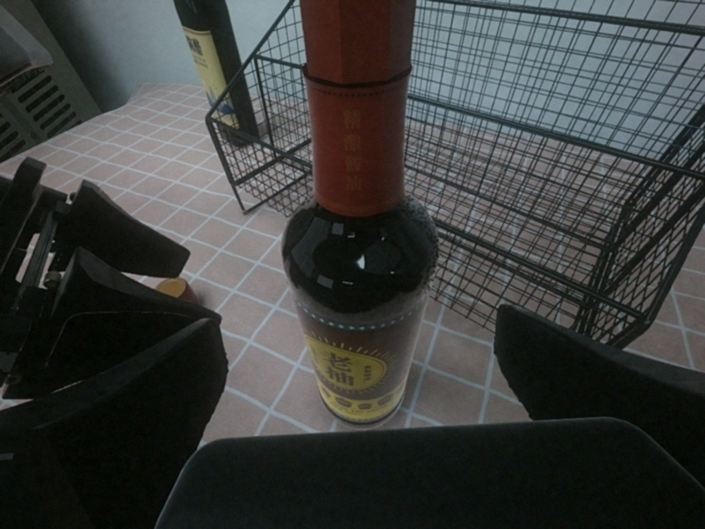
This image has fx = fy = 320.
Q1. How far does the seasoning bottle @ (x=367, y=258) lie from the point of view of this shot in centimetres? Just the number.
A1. 9.8

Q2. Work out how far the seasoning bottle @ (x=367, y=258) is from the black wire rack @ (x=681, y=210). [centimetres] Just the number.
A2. 18.1

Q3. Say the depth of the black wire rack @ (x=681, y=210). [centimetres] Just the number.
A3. 16.4

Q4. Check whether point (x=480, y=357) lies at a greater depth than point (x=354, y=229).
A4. yes

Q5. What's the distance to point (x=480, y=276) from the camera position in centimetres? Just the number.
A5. 30.4

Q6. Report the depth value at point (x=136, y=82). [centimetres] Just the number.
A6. 71.0

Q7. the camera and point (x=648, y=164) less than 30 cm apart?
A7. yes

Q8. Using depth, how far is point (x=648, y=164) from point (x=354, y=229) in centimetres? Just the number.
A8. 17.0

